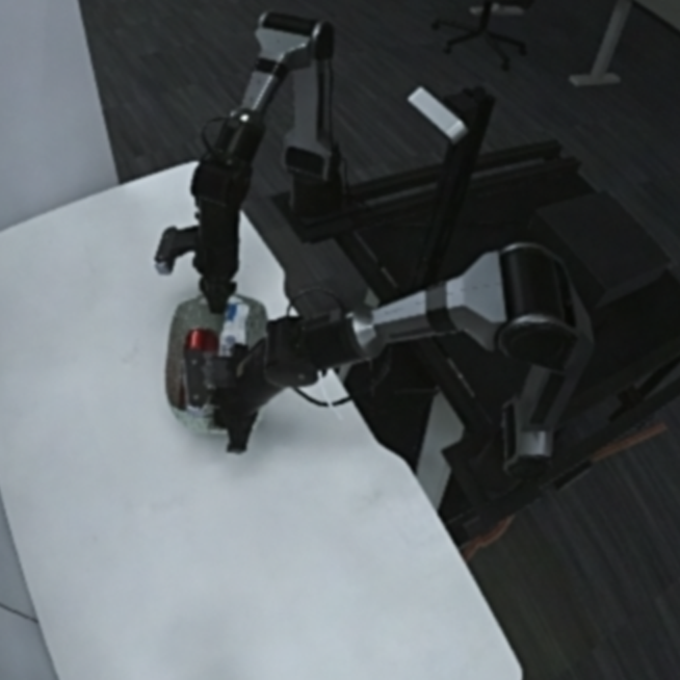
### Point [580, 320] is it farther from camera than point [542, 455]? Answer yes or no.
No

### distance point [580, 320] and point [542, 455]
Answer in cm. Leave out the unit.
23.1

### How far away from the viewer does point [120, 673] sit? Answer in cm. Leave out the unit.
63.4

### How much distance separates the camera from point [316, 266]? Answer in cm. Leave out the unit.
208.0

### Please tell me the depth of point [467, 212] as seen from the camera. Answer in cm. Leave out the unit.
123.4

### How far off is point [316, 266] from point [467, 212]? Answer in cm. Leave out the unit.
92.2

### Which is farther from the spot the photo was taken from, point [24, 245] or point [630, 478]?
point [630, 478]

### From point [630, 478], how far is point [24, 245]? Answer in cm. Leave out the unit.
189.3

